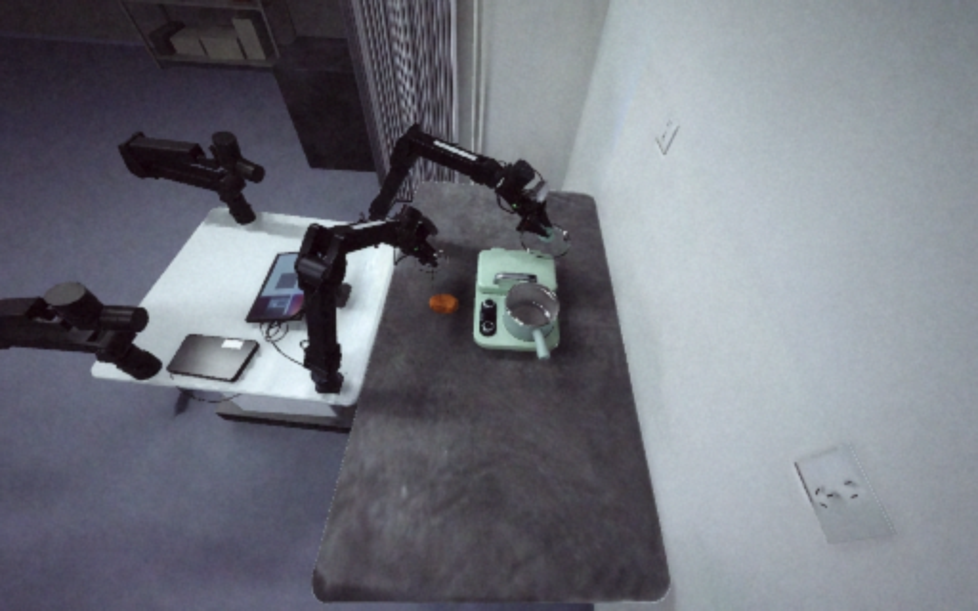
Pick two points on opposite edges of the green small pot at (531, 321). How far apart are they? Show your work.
Actual span ≈ 18.5 cm
Opposite edges: (524, 341), (536, 282)
Span in pixels = √((536 − 524)² + (341 − 282)²) = 60 px
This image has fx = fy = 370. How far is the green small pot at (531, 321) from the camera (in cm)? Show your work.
Depth = focal length × actual span ÷ span in pixels = 370 × 18.5 ÷ 60 = 114.1 cm
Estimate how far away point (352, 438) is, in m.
0.96
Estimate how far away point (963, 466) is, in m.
0.35
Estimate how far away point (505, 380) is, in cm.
107.7
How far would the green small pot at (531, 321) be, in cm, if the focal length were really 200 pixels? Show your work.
Depth = focal length × actual span ÷ span in pixels = 200 × 18.5 ÷ 60 = 61.7 cm
